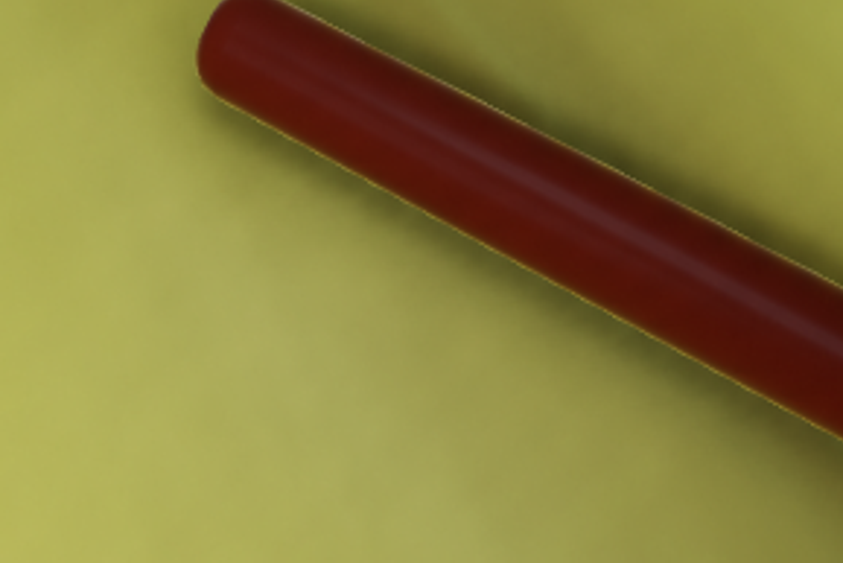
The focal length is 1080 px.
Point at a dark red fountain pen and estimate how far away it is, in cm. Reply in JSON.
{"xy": [363, 123], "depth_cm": 10.2}
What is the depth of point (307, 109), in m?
0.103
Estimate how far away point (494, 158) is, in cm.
10.1
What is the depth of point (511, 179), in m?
0.101
